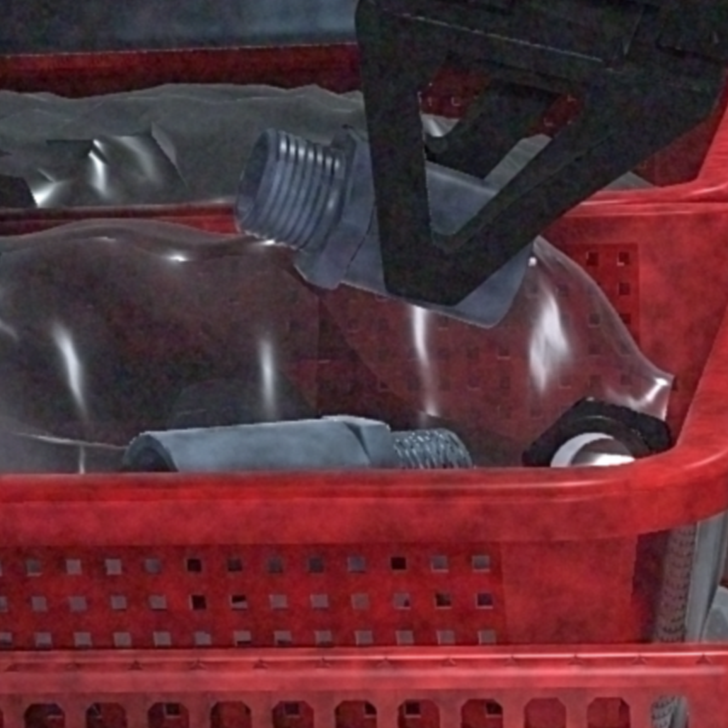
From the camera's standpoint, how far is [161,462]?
0.735 metres

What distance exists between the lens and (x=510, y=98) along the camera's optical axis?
0.684 metres

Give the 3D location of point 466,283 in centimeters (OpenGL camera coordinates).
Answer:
(1.9, 1.5, -67.2)

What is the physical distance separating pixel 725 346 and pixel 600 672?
0.113 m

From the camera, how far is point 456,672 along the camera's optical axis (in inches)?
25.56

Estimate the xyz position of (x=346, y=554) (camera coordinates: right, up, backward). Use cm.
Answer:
(-0.3, -3.6, -66.0)

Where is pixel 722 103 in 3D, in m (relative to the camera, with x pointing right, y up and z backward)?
(0.119, 0.087, -1.176)

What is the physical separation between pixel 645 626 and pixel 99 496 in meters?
0.106

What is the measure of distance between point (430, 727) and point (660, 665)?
52mm

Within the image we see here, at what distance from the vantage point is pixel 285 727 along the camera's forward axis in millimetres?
678

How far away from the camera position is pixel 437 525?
640mm

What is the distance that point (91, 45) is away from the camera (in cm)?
85.3

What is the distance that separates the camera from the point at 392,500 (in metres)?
0.640

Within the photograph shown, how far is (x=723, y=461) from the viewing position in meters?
0.649

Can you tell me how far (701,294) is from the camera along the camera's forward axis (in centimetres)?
89.7

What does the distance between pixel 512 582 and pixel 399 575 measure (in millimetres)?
21

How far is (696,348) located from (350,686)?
0.269 m
